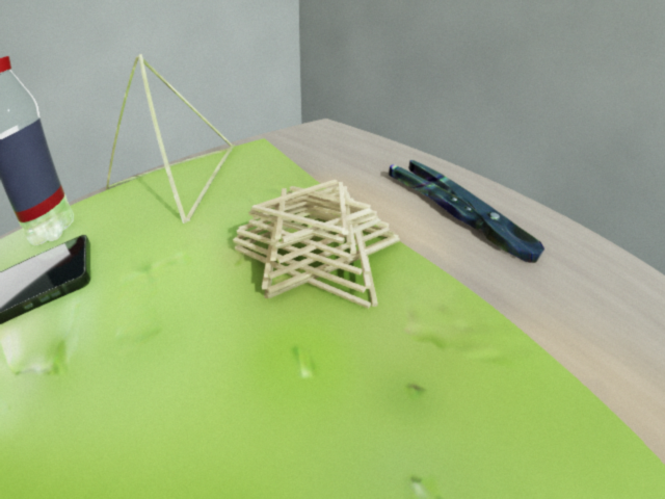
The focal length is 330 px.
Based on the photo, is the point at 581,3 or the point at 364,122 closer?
the point at 581,3

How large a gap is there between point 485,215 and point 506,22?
78.8cm

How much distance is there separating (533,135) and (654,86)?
0.39 m

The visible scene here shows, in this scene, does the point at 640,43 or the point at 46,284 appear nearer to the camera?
the point at 46,284

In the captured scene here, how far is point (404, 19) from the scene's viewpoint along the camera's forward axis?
3.121 ft

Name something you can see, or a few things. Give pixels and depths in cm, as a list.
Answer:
- clear plastic bottle [19,108]: 20.2 cm
- black smartphone [35,278]: 22.7 cm

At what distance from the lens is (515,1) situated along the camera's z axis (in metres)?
0.64

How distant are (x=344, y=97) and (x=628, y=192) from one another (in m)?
1.16

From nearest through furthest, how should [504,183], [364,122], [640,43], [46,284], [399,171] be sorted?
[46,284], [399,171], [640,43], [504,183], [364,122]

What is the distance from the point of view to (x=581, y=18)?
523mm

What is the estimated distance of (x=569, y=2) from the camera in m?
0.52

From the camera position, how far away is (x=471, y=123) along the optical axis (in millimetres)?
948

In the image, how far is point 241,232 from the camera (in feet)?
0.87

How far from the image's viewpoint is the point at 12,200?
237 mm

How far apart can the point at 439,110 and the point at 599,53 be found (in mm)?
574

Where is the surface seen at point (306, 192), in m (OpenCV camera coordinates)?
(-0.022, -0.048, 0.277)

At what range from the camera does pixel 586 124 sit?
0.65 m

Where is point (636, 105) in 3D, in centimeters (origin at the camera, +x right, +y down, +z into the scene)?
(73.2, -34.7, 51.3)
